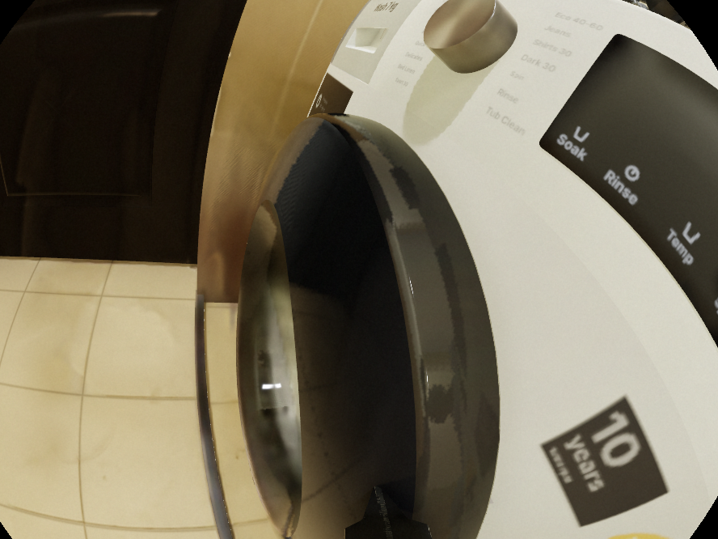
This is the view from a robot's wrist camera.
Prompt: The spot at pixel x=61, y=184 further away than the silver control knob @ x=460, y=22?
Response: Yes.

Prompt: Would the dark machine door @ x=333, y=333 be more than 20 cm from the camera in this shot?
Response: No.

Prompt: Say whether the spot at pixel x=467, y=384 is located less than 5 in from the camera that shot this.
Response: Yes.

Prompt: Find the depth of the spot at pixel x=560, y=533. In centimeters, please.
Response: 6.9 cm.

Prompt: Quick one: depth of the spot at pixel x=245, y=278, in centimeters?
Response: 43.8 cm.

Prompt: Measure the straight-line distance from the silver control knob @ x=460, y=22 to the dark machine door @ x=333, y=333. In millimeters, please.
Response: 171 mm.

